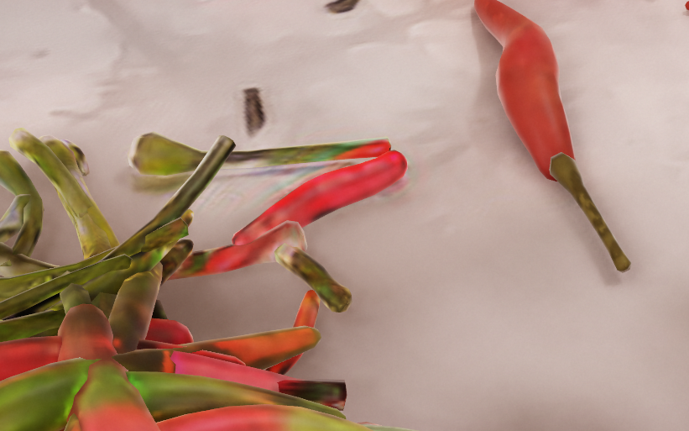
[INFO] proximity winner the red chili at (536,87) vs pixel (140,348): pixel (140,348)
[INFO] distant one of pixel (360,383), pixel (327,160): pixel (327,160)
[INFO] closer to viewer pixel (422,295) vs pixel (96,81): pixel (422,295)
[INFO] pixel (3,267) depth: 10.6 inches
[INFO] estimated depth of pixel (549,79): 11.3 inches
